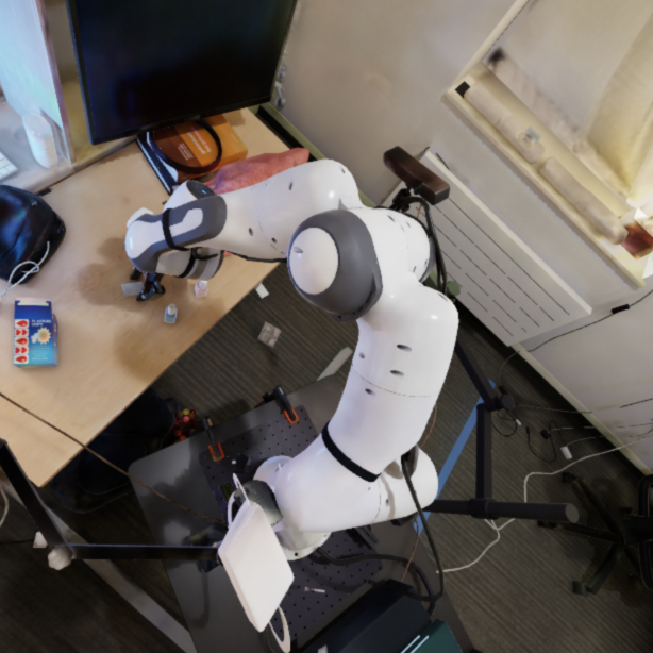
Prompt: If I'm looking through this camera, how far away is the monitor at (222, 22)? Answer in a sentence.
Response: It's roughly 87.4 cm from the lens.

Prompt: Which is nearer in depth, the rolled towel at (588, 204) or the point at (20, 176)? Answer in a sentence.
Response: The point at (20, 176) is in front.

Prompt: Between the point at (107, 137) and the point at (131, 581), which is at greater depth? Tell me briefly.
Response: Looks like the point at (131, 581).

Prompt: Distance of the point at (127, 331) from the lens? Tell me briefly.
Response: 84.6 cm.

